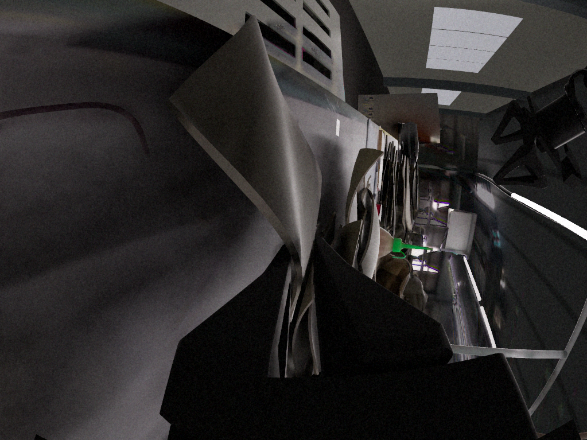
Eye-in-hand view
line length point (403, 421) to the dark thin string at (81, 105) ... 111 mm
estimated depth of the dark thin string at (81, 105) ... 67 mm
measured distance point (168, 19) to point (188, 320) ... 136 mm
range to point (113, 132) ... 83 mm
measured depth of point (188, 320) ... 130 mm
